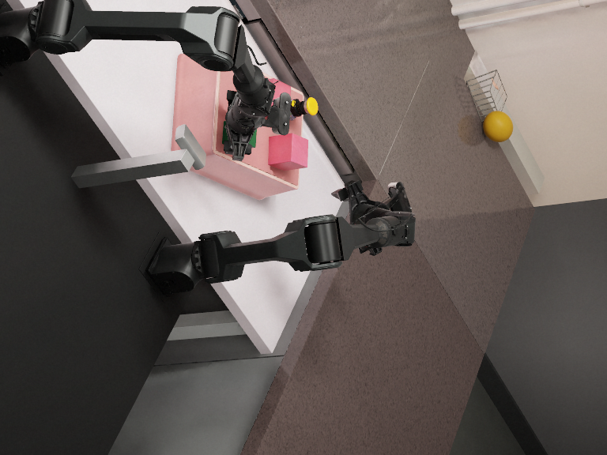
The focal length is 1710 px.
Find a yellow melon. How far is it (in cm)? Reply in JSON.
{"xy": [496, 124], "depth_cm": 427.4}
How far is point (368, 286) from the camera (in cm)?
379.4
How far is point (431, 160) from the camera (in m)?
4.090
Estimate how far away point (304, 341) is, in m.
3.567
